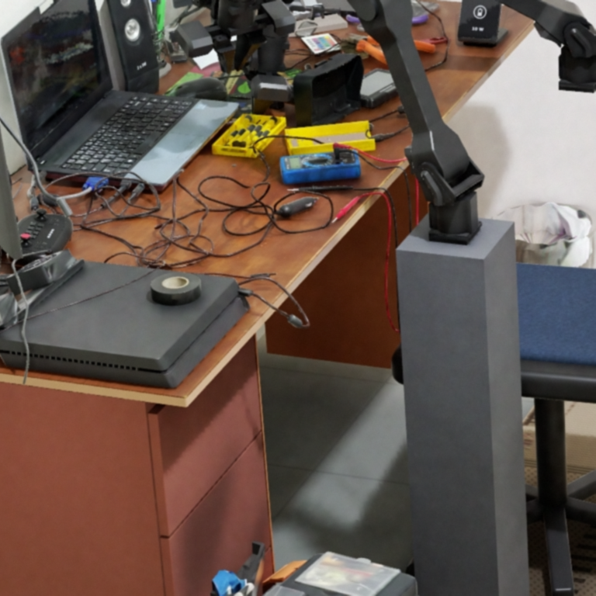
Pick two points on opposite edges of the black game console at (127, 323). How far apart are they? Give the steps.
Physical size ≈ 26.3 cm
Edge pixels: (42, 314), (224, 335)
Size in pixels = √((224 - 42)² + (335 - 314)²) = 183 px
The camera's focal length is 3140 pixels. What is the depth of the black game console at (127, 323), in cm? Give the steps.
Depth = focal length × physical size / size in pixels = 3140 × 26.3 / 183 = 451.3 cm
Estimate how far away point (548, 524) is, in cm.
520.3
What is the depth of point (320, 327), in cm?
601.4
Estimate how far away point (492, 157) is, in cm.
603.9
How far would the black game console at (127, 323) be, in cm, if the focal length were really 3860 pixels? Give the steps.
Depth = focal length × physical size / size in pixels = 3860 × 26.3 / 183 = 554.7 cm
